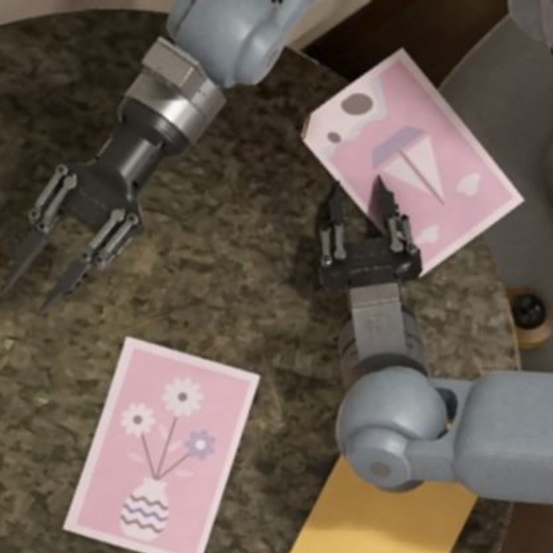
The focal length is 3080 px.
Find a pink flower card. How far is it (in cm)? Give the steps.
Pixel: (192, 427)
Opposite edges: (130, 548), (192, 355)
Size in pixels = sqrt((192 - 130)^2 + (548 - 355)^2) = 203 px
Real size ≈ 18.7 cm
Depth = focal length * real size / size in pixels = 3080 * 18.7 / 203 = 283.7 cm
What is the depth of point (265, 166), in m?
2.869
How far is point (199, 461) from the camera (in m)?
2.793
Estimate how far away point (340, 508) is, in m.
2.777
